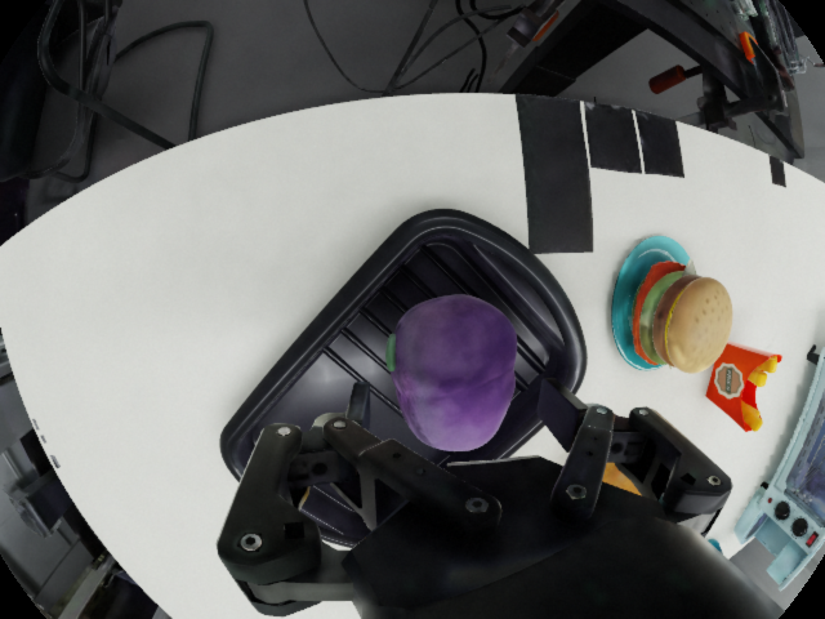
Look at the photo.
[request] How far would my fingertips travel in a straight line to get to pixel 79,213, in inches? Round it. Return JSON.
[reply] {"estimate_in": 13}
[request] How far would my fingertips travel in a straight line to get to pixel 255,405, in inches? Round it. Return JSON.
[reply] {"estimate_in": 5}
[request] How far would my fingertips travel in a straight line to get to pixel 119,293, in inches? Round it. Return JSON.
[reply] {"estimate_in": 10}
